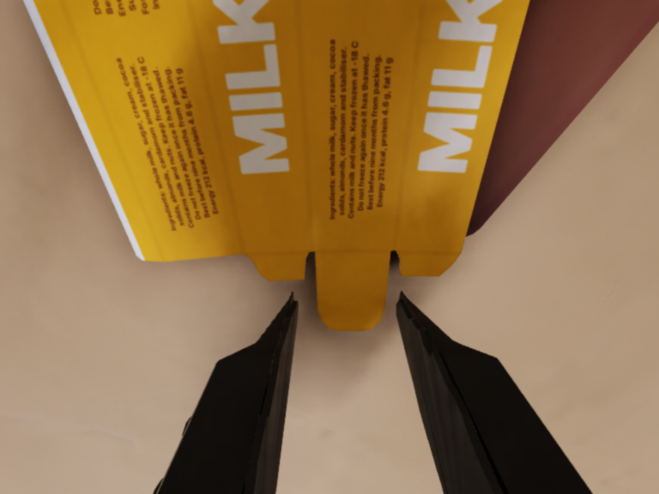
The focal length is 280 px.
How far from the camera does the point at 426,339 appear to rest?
0.064m

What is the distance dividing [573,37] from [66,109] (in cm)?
13.9

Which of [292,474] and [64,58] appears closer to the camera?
[64,58]

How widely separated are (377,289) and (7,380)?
0.160 meters

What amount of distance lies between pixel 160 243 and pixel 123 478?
0.144m

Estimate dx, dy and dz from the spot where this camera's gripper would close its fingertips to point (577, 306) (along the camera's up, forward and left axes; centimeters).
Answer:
(-0.7, 2.4, -9.7)

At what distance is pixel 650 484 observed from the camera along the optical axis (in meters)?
0.159

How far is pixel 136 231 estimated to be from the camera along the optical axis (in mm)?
78

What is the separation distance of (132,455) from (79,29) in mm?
172

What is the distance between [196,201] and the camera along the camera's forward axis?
0.245 feet

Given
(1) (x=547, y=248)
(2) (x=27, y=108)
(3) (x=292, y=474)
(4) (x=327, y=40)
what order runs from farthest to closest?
(3) (x=292, y=474), (1) (x=547, y=248), (2) (x=27, y=108), (4) (x=327, y=40)

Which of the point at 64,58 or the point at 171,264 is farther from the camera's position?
the point at 171,264

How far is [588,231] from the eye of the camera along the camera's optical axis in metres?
0.104

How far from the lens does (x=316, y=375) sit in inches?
4.85

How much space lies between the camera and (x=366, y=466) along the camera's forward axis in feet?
0.477

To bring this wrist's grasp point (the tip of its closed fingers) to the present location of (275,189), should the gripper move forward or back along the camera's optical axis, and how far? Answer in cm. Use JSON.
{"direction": "back", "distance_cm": 1.8}

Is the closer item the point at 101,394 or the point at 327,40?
the point at 327,40

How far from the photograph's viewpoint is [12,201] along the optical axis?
0.305 ft

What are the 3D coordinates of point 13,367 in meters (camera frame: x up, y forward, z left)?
(-0.050, 0.115, 0.131)

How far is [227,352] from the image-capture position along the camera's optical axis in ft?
0.385

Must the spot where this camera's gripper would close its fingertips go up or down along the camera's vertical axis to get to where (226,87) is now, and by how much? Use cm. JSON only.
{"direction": "up", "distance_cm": 5.5}

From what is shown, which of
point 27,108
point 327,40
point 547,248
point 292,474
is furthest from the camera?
point 292,474

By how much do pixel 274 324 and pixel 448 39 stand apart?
3.04 inches

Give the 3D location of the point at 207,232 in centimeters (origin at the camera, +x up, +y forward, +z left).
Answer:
(0.4, 7.8, 3.4)

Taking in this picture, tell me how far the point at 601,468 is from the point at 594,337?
0.095 meters

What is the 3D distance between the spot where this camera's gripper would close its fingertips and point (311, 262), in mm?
21

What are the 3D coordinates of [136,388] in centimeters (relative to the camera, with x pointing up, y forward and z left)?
(-6.2, 12.2, 8.4)
